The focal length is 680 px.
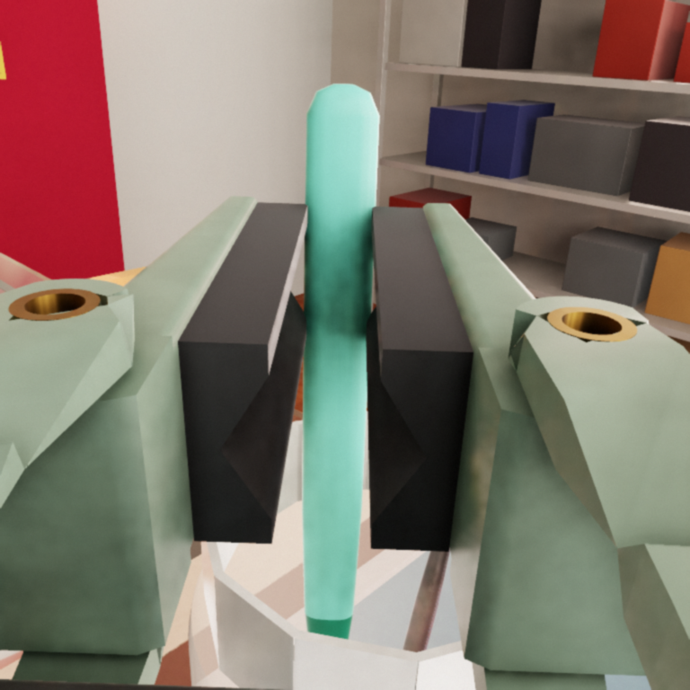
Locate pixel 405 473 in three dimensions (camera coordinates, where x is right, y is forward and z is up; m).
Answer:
(0.006, 0.063, -0.012)

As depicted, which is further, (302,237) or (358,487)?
(358,487)

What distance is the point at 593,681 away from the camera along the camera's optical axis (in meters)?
0.06

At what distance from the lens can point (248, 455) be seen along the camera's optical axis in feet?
0.21

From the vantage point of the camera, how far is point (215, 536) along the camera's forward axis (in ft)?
0.21

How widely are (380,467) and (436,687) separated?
0.04 meters

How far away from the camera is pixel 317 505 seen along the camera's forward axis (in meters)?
0.12

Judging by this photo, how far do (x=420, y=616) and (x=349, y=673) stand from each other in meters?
0.06

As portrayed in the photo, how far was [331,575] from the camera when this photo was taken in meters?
0.13

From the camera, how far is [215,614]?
10.0cm

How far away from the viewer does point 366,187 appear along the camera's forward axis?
0.321 feet

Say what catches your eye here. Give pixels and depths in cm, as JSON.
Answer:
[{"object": "metal spudger", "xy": [425, 608], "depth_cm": 14.0}, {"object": "green toothbrush", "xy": [330, 262], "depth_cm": 10.2}]

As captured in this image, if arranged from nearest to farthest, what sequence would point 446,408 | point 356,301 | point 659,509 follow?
point 659,509
point 446,408
point 356,301

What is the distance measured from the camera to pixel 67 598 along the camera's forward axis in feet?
0.17

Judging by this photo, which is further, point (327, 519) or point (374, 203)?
point (327, 519)

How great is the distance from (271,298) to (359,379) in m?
0.05

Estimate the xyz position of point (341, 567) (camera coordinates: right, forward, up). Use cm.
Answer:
(-0.1, 12.8, -4.2)

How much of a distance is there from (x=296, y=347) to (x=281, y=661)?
4.2cm
